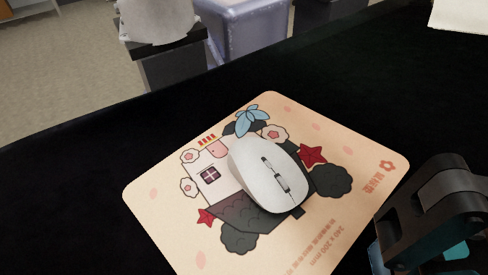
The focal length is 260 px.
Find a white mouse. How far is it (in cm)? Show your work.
Position in the image: (259, 172)
Edge pixels: (235, 141), (298, 204)
Size in the image = √((298 − 235)² + (204 − 141)²) = 89 px
Actual size ≈ 9.6 cm
Distance from the camera = focal length × actual size ÷ size in the image = 260 × 9.6 ÷ 89 = 28.0 cm
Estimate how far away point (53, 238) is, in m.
0.27
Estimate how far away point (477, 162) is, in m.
0.28
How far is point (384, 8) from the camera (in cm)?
60.4
